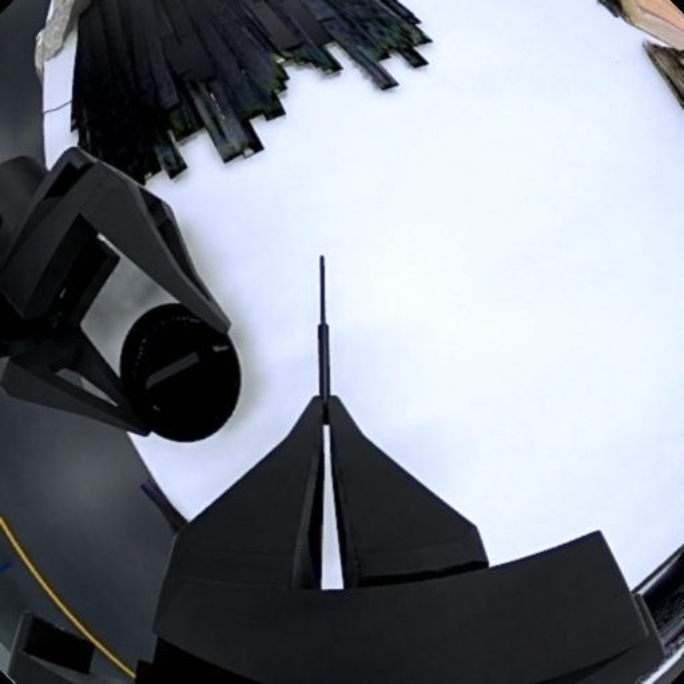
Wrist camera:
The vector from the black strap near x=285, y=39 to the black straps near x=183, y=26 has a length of 10cm.
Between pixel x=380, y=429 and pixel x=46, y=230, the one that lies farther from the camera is pixel x=380, y=429.
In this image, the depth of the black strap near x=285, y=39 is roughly 16cm.
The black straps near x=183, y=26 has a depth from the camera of 16cm.
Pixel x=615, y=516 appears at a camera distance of 19cm.
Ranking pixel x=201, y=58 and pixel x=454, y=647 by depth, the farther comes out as pixel x=201, y=58.
